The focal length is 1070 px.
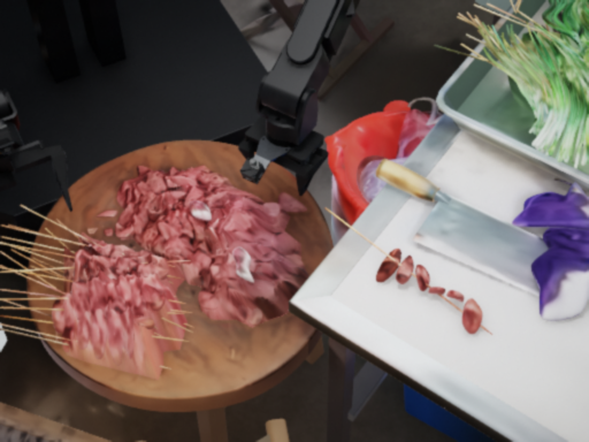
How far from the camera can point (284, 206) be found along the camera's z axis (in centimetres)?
173.8

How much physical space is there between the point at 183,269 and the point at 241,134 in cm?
42.4

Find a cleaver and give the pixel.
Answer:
(451, 219)

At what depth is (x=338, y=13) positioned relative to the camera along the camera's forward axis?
1508 mm

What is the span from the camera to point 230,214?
1666mm

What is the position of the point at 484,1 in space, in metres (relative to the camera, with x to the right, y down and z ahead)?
(0.376, -0.433, 2.119)

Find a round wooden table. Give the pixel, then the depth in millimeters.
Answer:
[232, 348], 1594 millimeters

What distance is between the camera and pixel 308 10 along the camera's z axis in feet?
4.946

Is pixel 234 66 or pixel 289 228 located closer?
pixel 289 228

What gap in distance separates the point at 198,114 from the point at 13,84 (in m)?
0.366

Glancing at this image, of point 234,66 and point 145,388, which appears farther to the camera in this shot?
point 234,66

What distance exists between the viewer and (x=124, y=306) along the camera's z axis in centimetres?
156.9

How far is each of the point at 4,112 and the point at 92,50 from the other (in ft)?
2.064

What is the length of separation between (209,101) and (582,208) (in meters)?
0.789

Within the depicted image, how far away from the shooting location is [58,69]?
6.643ft

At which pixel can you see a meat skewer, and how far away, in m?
(394, 261), 1.474 m

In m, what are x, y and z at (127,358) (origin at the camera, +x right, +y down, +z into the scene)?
(-0.244, 0.201, 1.565)

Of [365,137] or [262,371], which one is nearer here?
[262,371]

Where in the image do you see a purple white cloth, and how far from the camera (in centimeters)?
(566,274), 145.4 centimeters

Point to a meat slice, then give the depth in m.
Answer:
[296,205], 1.739 m

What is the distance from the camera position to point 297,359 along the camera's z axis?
1.604m

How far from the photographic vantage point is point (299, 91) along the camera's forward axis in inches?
58.73
